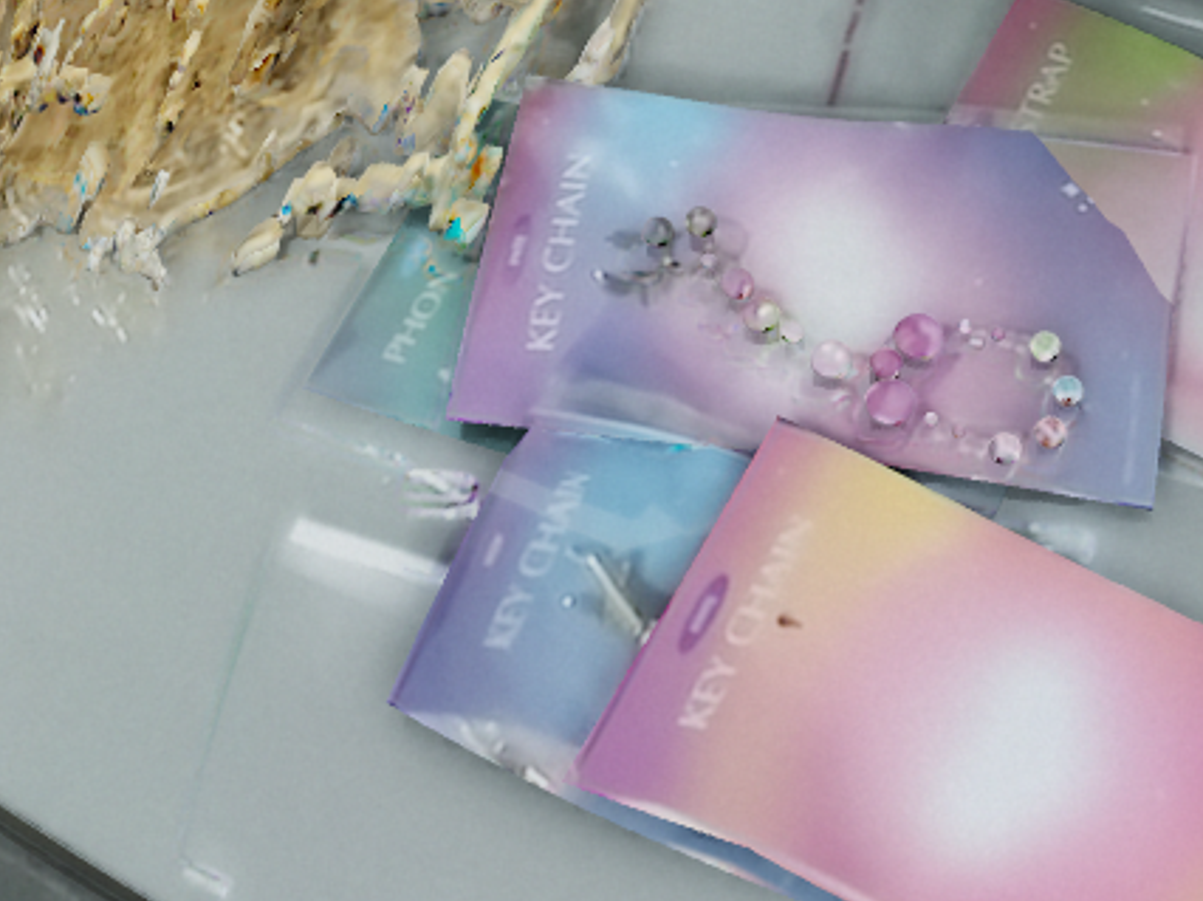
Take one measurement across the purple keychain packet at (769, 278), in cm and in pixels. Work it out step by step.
Real size ≈ 15.0 cm
Edge pixels: (486, 242), (1171, 331)
Apparent size = √((1171 - 486)² + (331 - 242)²) = 691 px
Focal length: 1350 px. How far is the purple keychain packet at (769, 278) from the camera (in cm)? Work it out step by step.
Distance = focal length · real size / apparent size = 1350 · 15.0 / 691 = 29.3 cm
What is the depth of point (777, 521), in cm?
26.5
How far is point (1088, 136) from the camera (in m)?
0.289
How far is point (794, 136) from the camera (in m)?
0.298
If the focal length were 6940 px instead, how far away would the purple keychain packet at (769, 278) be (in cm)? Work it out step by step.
Distance = focal length · real size / apparent size = 6940 · 15.0 / 691 = 150.7 cm
